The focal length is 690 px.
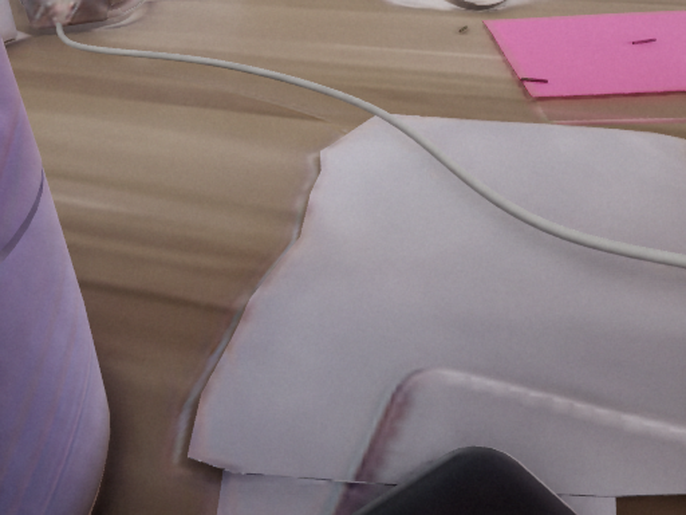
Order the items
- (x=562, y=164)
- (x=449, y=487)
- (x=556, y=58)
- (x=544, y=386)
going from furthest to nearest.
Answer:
1. (x=556, y=58)
2. (x=562, y=164)
3. (x=544, y=386)
4. (x=449, y=487)

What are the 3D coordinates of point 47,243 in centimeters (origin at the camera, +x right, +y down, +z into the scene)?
(-4.3, -0.2, 10.1)

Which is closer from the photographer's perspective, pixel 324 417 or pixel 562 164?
pixel 324 417

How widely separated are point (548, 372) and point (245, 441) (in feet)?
0.215

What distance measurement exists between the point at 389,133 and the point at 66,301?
0.164 meters

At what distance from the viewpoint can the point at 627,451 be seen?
13.2cm

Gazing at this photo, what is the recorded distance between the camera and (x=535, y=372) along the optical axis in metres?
0.148

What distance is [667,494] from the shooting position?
0.408 ft

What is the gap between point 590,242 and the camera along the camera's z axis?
179mm

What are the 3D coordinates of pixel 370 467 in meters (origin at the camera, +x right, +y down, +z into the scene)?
(0.005, 0.040, 0.131)

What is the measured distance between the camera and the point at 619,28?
0.340 meters

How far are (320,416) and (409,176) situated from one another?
103 mm

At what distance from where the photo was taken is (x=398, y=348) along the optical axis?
0.156m

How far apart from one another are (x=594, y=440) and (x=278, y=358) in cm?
6.7

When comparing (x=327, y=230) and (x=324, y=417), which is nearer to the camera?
(x=324, y=417)

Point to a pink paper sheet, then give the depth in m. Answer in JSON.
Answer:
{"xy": [555, 59], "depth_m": 0.308}

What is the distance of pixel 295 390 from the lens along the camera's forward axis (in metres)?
0.146

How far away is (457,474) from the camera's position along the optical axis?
0.123m
